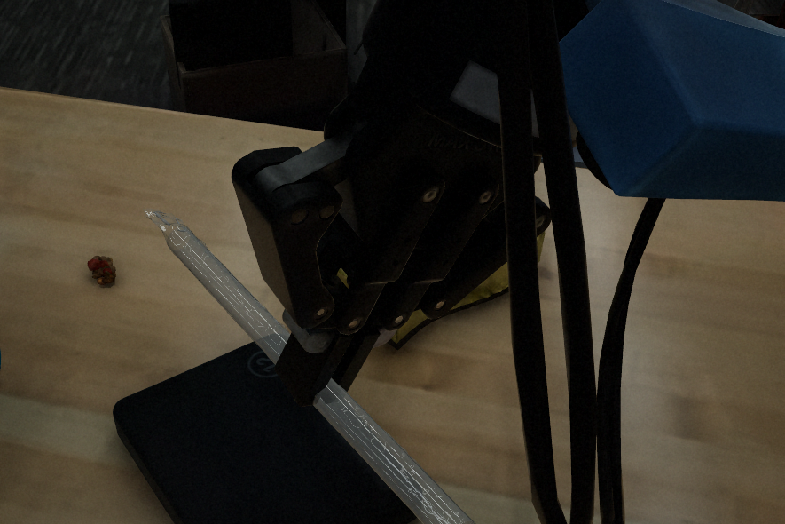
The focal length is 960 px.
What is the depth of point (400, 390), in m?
0.46
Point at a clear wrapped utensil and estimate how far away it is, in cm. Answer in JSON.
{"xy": [361, 423], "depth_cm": 34.3}
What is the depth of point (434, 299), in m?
0.35
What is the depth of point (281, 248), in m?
0.28
